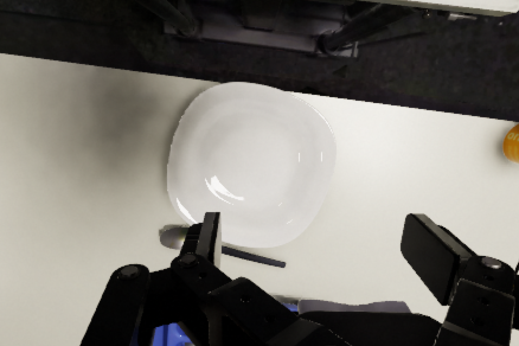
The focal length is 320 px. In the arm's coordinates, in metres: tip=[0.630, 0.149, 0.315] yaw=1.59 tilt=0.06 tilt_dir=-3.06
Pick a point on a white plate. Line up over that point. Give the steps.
White plate: at (234, 135)
Where the gripper would land: (271, 135)
Error right in the picture ~ -0.051 m
Error up in the picture ~ 0.000 m
Picture right, in the arm's axes = (cos(yaw), sin(yaw)) = (cos(1.59), sin(1.59)) = (-0.019, 1.000)
Picture up, in the arm's axes = (-sin(yaw), cos(yaw)) = (-1.000, -0.019)
Move = error right * picture right + error up * picture up = -0.051 * (-0.019, 1.000) + 0.000 * (-1.000, -0.019) = (0.001, -0.051) m
Target = tip + move = (0.630, 0.149) + (0.001, -0.051) = (0.631, 0.098) m
Length of the move = sqrt(0.001**2 + (-0.051)**2) = 0.051 m
Lined up before the move (within 0.02 m)? 0.051 >= 0.02, so no
